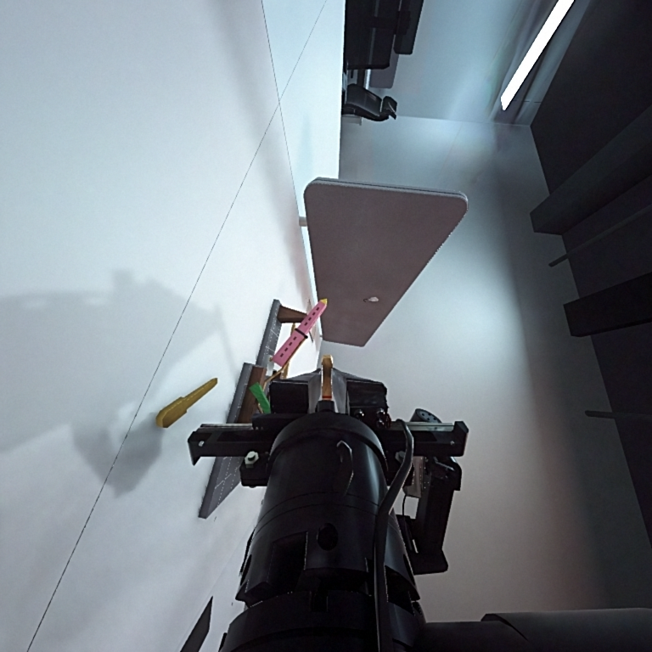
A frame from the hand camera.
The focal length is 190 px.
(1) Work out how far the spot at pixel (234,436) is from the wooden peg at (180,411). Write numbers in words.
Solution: Eighty-six millimetres.
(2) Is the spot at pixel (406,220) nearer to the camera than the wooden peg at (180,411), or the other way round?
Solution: The wooden peg at (180,411).
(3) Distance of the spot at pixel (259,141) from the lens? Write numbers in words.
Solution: Two hundred thirty-six millimetres.
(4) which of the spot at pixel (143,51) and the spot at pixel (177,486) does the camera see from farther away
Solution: The spot at pixel (177,486).
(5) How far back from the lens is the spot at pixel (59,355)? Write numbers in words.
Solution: Ninety-four millimetres.
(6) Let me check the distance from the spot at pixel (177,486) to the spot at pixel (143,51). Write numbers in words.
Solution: Three hundred thirty-one millimetres.
